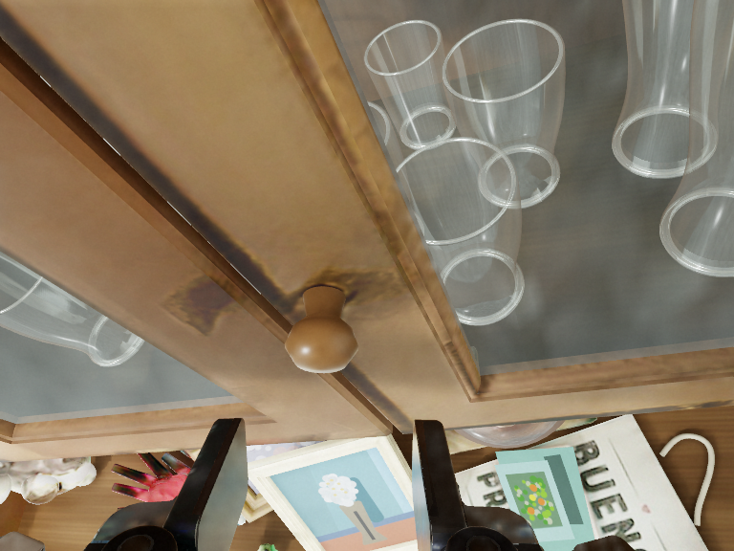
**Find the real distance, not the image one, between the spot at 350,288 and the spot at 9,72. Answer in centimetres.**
11.5 cm

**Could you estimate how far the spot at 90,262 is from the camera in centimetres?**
17.7 cm

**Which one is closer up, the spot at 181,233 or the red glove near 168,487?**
the spot at 181,233

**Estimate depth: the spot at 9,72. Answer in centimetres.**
11.7 cm

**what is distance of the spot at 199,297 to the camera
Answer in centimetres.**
19.6 cm

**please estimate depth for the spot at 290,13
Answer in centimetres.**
10.7 cm

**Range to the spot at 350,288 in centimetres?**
19.3 cm

